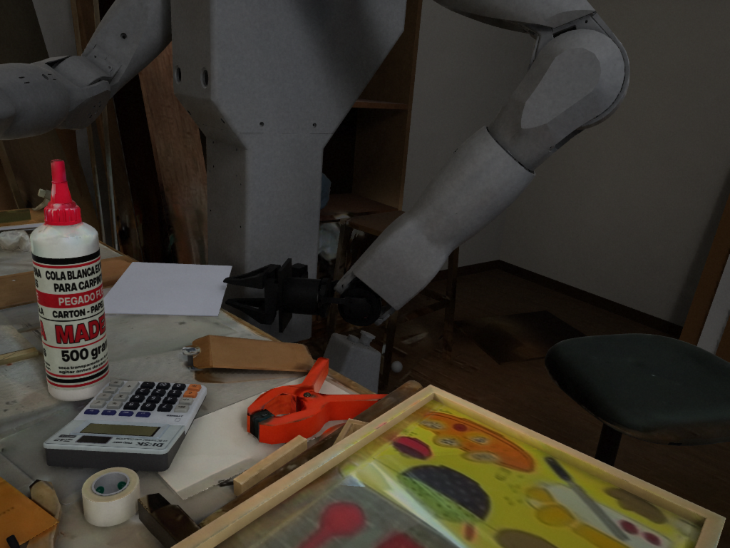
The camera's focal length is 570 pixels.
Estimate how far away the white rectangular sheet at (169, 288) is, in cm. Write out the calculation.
Real span: about 17.4 cm
Edge pixels: (112, 287), (225, 290)
Apparent span = sqrt((225 - 112)^2 + (290 - 287)^2) = 113 px
Depth = focal length * real span / apparent span = 570 * 17.4 / 113 = 87.8 cm
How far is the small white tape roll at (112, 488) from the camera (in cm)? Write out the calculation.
Real span: about 4.7 cm
Edge pixels: (109, 468), (113, 525)
Apparent span = sqrt((113 - 109)^2 + (525 - 468)^2) = 57 px
Depth = focal length * real span / apparent span = 570 * 4.7 / 57 = 47.0 cm
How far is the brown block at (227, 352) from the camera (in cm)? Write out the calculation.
Real span: about 15.8 cm
Edge pixels: (182, 351), (310, 354)
Apparent span = sqrt((310 - 182)^2 + (354 - 351)^2) = 128 px
Depth = focal length * real span / apparent span = 570 * 15.8 / 128 = 70.4 cm
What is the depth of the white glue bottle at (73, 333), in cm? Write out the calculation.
Real span: about 18.6 cm
Edge pixels: (63, 225), (80, 400)
Apparent span = sqrt((80 - 63)^2 + (400 - 225)^2) = 176 px
Depth = focal length * real span / apparent span = 570 * 18.6 / 176 = 60.2 cm
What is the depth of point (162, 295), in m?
0.882
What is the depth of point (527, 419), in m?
2.282
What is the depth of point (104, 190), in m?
2.391
